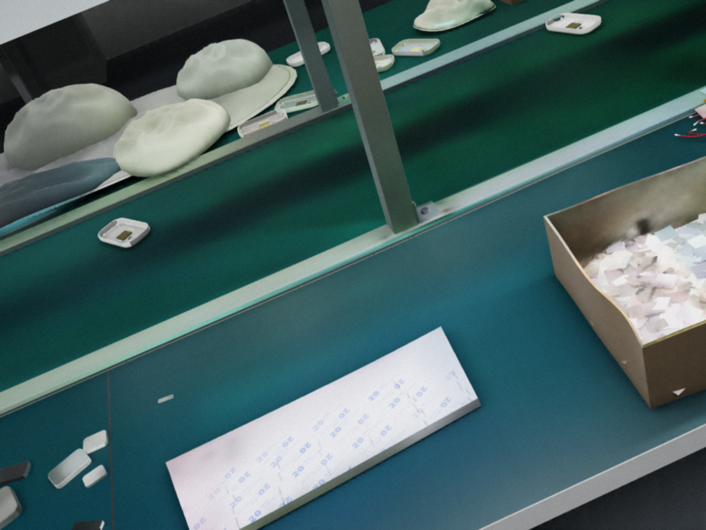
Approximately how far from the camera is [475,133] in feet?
3.740

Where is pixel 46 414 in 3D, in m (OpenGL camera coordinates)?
(-0.384, -0.188, -0.919)

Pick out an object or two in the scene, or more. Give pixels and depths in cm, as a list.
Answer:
- casing (138,229): 122.4 cm
- brown cardboard box (641,205): 80.2 cm
- white rectangular slab (264,480): 71.7 cm

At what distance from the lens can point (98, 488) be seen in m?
0.793

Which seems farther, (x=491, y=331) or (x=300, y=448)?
(x=491, y=331)

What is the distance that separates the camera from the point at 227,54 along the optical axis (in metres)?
1.535

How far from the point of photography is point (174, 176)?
1.326 metres

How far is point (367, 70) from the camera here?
0.855 metres

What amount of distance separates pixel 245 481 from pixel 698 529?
980 mm

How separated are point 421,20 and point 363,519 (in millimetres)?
1136

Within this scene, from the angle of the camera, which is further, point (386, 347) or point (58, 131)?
point (58, 131)

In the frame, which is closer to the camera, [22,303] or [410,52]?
[22,303]

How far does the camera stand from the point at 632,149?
981 mm

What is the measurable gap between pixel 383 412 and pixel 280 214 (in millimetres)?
472

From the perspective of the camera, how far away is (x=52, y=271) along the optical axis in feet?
3.958

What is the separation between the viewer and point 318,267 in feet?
3.174

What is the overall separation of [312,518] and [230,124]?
0.920 meters

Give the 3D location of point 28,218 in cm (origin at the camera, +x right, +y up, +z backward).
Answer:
(-59.0, 8.4, -133.5)
